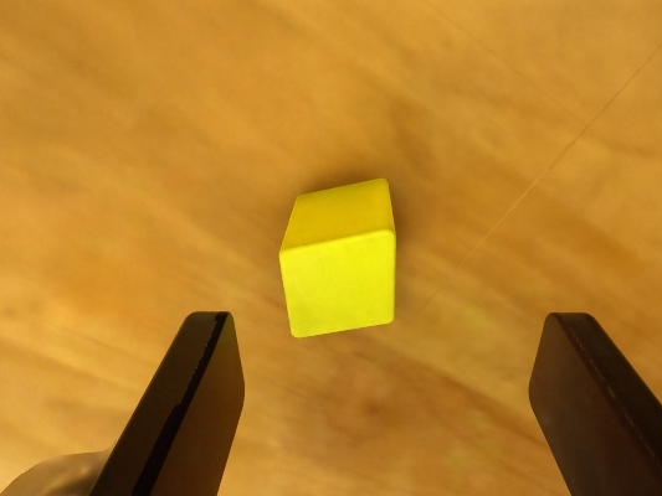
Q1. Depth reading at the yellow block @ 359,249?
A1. 107 millimeters

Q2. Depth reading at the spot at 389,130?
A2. 128 millimeters

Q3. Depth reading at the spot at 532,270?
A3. 147 millimeters

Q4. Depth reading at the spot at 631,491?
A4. 52 millimeters

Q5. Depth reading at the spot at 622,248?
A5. 141 millimeters

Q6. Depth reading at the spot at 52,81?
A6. 127 millimeters

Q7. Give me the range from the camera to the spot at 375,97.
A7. 123 millimeters

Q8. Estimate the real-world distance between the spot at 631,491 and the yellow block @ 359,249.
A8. 69 millimeters

